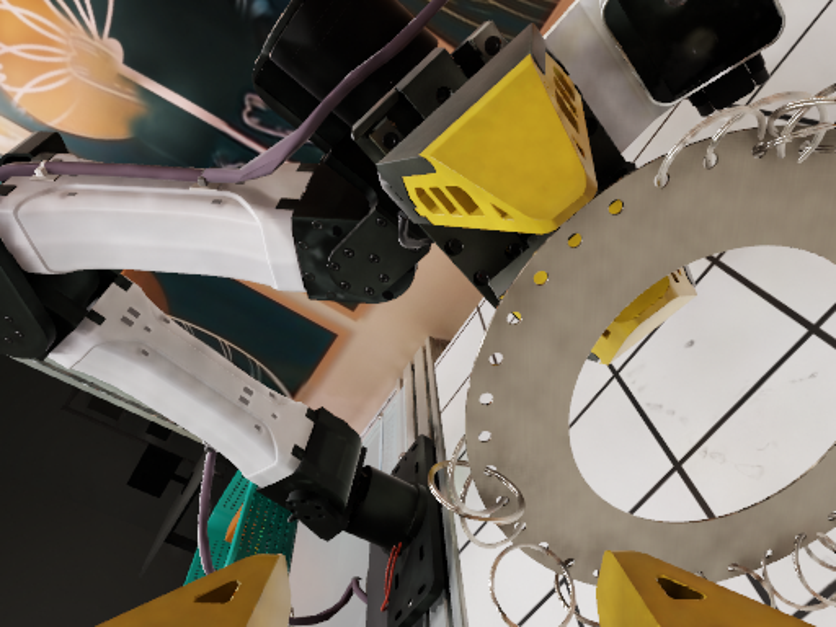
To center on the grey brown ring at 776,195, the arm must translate right.
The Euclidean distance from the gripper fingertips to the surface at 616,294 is 8 centimetres.
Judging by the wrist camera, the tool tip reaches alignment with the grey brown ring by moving up.
